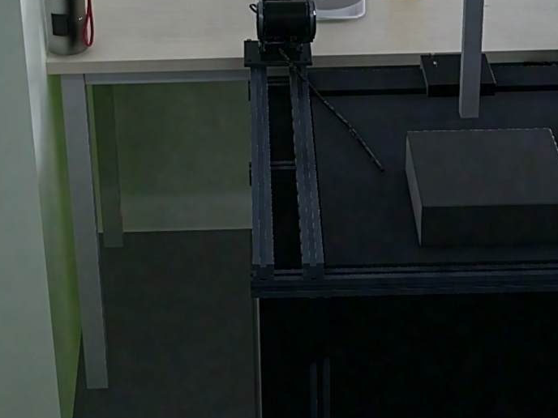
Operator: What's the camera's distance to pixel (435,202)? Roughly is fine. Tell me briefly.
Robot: 8 ft.
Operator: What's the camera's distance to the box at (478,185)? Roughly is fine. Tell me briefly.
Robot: 8 ft.
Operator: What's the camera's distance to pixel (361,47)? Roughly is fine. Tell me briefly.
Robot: 10 ft.
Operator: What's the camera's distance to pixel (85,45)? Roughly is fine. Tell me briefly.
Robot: 10 ft.
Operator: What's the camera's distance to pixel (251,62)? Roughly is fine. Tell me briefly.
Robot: 10 ft.
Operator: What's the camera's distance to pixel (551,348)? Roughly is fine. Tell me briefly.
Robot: 8 ft.
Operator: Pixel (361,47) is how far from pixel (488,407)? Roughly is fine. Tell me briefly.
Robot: My estimate is 3 ft.
